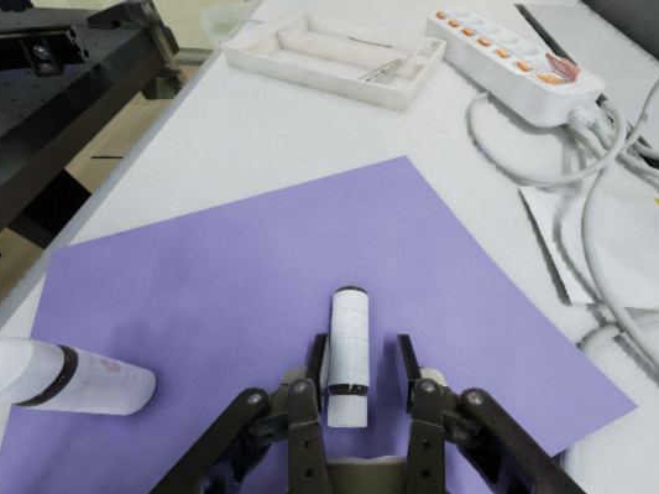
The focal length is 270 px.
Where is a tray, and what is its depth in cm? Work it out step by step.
Position in the image: (299, 60)
Opposite edges: (239, 35), (429, 78)
Size in the image = √((429 − 239)² + (78 − 35)²) = 195 px
Real size ≈ 29.0 cm
Distance = focal length × real size ÷ size in the image = 270 × 29.0 ÷ 195 = 40.2 cm
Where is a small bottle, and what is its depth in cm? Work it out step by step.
Position in the image: (349, 379)
Opposite edges: (348, 286), (348, 427)
Size in the image = 427 − 286 = 141 px
Real size ≈ 7.7 cm
Distance = focal length × real size ÷ size in the image = 270 × 7.7 ÷ 141 = 14.7 cm
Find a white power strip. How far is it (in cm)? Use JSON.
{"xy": [531, 72], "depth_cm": 31.2}
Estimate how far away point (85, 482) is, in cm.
13.8
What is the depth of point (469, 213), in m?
0.25
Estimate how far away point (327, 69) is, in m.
0.40
